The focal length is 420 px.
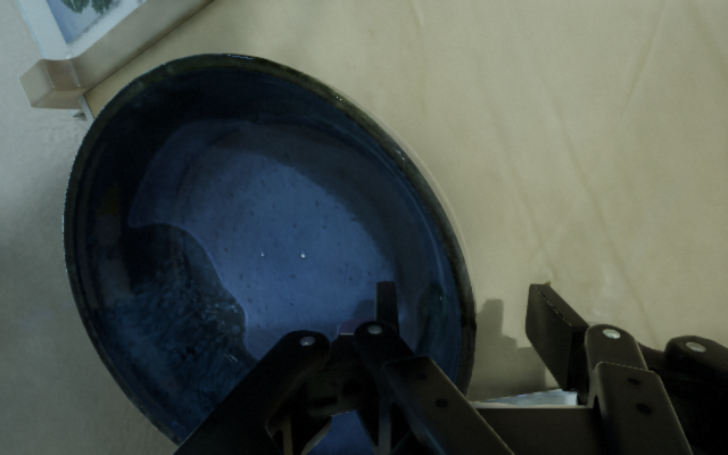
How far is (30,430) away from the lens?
0.289m

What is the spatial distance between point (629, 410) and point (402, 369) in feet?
0.143

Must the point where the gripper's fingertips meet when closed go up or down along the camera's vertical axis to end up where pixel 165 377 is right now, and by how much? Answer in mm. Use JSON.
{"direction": "down", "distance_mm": 47}

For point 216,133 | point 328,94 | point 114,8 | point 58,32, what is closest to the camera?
point 328,94

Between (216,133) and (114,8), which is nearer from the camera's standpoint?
(216,133)

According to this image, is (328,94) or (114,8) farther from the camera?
(114,8)

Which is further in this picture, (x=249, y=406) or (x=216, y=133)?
(x=216, y=133)

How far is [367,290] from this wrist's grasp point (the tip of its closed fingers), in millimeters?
55

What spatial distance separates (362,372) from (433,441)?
0.042 m

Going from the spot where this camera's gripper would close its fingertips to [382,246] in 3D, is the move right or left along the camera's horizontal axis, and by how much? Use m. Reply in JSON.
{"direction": "left", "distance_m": 0.028}

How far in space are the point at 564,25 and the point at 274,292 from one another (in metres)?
0.182

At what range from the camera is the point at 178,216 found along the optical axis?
22.3 centimetres

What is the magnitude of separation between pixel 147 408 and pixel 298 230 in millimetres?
113

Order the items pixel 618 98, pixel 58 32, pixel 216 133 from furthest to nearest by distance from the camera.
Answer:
pixel 58 32
pixel 216 133
pixel 618 98

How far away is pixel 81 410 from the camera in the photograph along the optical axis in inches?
12.61

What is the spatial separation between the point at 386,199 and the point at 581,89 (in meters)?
0.090

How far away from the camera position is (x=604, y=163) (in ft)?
0.559

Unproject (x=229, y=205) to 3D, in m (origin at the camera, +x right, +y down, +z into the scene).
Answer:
(-0.070, -0.012, 0.219)

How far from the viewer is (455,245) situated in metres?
0.130

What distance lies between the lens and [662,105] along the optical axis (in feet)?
0.523

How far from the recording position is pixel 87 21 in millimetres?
350

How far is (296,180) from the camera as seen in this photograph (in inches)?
8.06

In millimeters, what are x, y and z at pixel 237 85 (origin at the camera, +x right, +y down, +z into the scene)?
(-48, -53, 159)

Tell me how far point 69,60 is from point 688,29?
30.6 cm

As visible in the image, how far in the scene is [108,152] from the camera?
0.590 feet

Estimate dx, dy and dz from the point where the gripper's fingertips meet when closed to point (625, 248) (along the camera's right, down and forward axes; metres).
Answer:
(0.071, -0.020, 0.008)

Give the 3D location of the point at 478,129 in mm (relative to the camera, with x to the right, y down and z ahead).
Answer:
(50, -43, 184)
